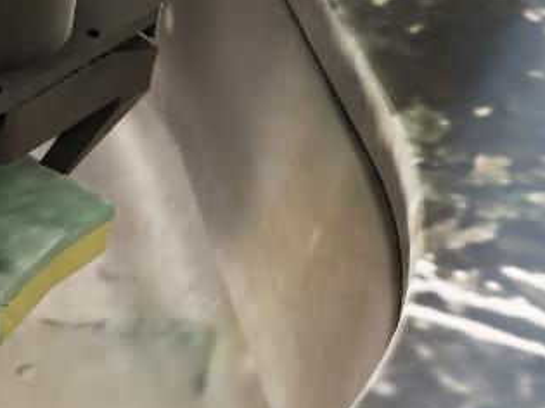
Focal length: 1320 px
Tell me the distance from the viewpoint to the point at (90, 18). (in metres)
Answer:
It's 0.391 m away.
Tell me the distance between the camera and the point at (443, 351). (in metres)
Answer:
That's 0.294 m.
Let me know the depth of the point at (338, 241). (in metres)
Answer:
Somewhere near 0.394 m.
